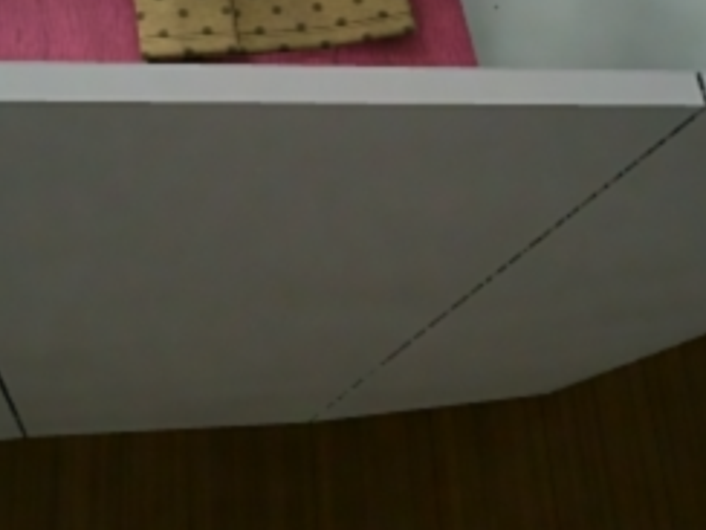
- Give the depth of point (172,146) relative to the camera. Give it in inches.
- About 19.0 inches.
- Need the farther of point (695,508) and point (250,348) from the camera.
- Point (695,508).
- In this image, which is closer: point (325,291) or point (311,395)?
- Point (325,291).
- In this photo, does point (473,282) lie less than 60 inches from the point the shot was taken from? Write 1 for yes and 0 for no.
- 1
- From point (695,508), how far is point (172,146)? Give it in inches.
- About 56.9 inches.
